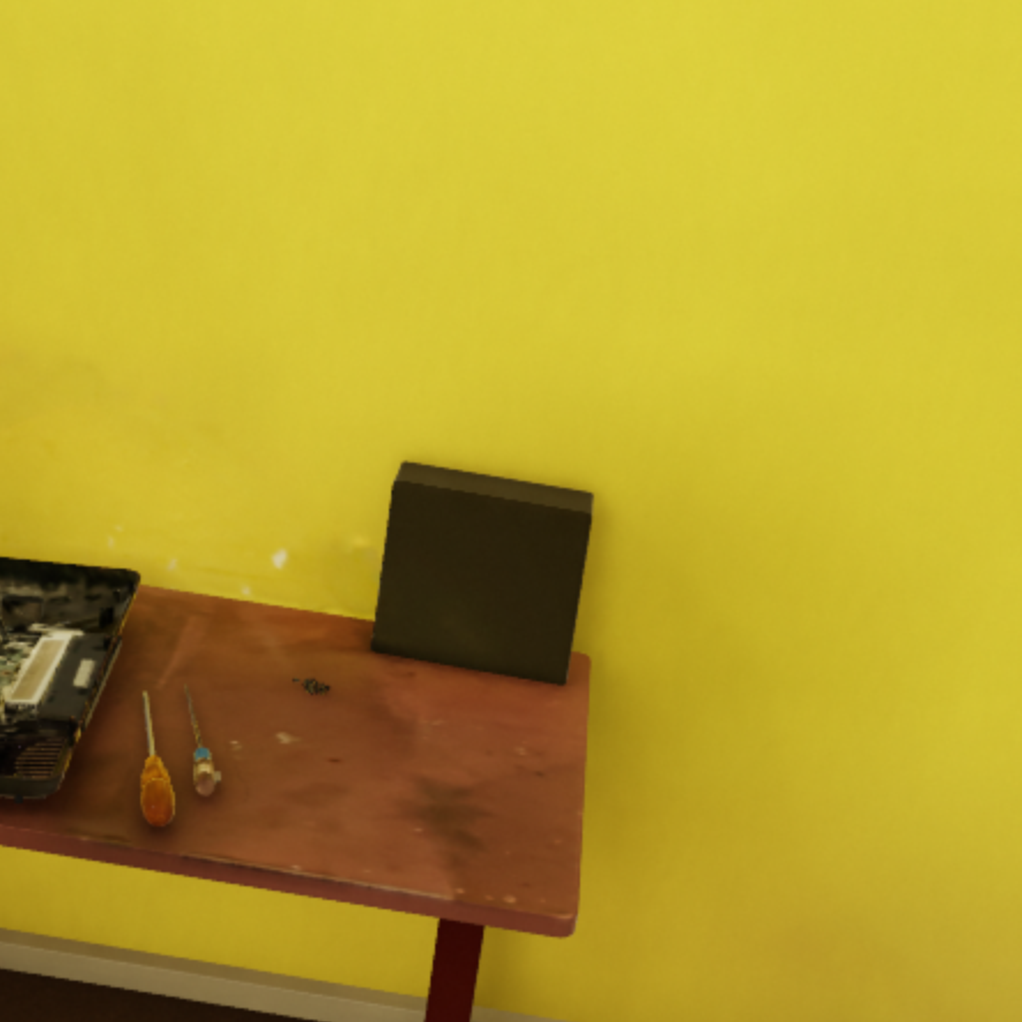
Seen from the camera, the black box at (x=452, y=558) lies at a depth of one hundred forty-five centimetres.
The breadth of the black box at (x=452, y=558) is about eighteen centimetres.
